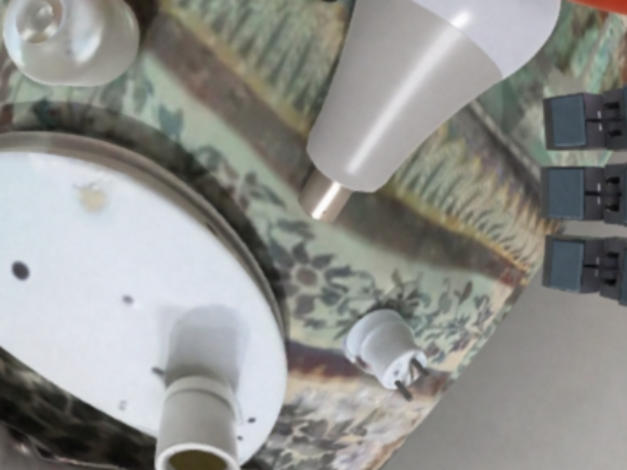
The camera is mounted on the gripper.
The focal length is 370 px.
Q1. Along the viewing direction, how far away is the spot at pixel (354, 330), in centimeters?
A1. ~23.1 centimeters.

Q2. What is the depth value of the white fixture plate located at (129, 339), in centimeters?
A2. ~16.1 centimeters.

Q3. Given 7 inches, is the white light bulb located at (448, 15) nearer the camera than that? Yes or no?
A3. Yes.

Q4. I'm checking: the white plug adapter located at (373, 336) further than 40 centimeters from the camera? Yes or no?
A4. No.

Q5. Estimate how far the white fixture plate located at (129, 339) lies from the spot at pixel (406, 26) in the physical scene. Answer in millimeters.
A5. ~179 millimeters.

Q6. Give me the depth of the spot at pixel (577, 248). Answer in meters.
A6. ~0.128 meters.

